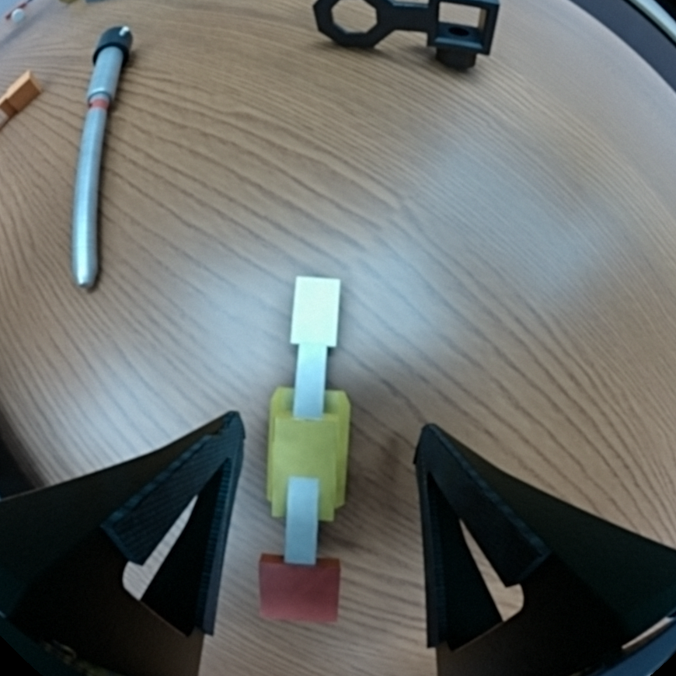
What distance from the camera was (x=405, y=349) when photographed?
0.395 feet

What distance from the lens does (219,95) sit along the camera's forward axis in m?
0.132

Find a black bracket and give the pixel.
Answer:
(449, 43)

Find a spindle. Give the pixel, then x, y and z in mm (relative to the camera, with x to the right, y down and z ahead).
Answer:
(117,47), at (-148, -186, 114)

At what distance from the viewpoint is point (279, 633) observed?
10.3 centimetres

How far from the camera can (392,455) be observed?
0.116 meters

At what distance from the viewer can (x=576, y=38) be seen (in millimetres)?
169

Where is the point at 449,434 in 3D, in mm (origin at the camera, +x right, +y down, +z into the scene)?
(28, 25, 77)

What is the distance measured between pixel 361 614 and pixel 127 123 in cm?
27.5

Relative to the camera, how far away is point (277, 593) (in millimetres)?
76

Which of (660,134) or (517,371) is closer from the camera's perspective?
(517,371)

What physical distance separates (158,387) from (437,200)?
0.462ft

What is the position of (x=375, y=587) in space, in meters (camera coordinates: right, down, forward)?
(0.015, 0.106, 0.108)

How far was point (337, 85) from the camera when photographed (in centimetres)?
13.5

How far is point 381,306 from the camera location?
0.122 meters

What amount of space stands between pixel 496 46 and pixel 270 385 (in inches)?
10.91

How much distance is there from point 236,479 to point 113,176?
15.5 cm

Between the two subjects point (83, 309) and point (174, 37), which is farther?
point (174, 37)
